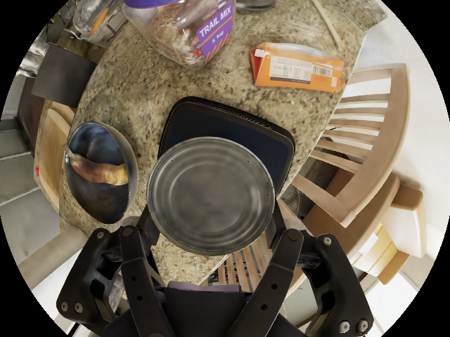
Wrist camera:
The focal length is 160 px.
1. Which way is the banana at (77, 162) from the fingertips, left or right, and how far (mm)? Just the number. Count right as positive.
-277
2. Q: fingertip offset to the wooden chair at (345, 200) in gripper frame (mm)? Just the number. Count right and down and forward as positive.
(236, 94, 76)
3. Say whether the orange snack package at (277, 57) is left of the gripper.
No.
4. How far does the hand have to reach forward to get level with the orange snack package (mm)? Just the number.
162
